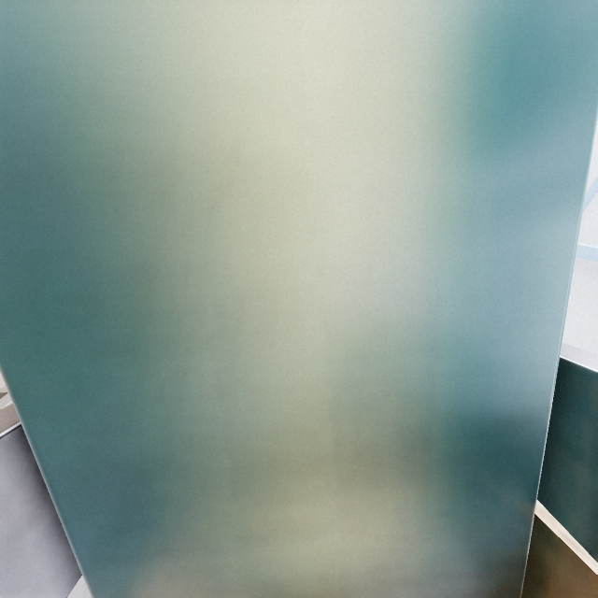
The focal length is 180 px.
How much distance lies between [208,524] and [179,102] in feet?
0.154

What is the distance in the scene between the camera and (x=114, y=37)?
0.048 feet

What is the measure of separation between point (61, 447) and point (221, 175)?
0.035 metres

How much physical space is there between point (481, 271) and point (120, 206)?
37 millimetres

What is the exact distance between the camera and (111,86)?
15mm

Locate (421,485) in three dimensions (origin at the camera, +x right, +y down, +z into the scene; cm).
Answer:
(1.7, 2.5, 2.4)

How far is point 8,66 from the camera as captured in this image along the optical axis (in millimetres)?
15

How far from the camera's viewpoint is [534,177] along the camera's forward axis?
19 mm

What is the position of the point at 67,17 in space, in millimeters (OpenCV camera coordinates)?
(-18, -22, 14)

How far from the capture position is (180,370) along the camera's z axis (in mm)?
20

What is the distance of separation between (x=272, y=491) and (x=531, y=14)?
5.6 cm

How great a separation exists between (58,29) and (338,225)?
2.8 centimetres

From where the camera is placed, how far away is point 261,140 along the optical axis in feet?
0.054

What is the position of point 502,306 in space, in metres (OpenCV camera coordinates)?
(0.023, 0.001, 0.021)

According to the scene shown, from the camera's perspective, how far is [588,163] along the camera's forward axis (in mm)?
19

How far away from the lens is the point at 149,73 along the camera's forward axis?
0.050 feet

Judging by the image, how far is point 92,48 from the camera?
0.015 meters
